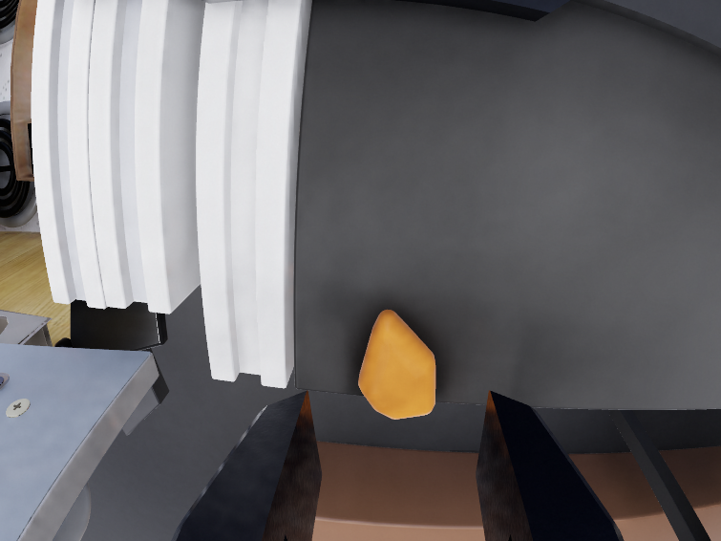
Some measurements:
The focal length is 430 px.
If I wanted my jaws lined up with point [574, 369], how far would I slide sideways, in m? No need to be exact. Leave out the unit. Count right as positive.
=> 0.04
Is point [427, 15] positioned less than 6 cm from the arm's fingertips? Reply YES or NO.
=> NO
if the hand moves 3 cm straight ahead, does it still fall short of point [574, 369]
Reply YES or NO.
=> NO
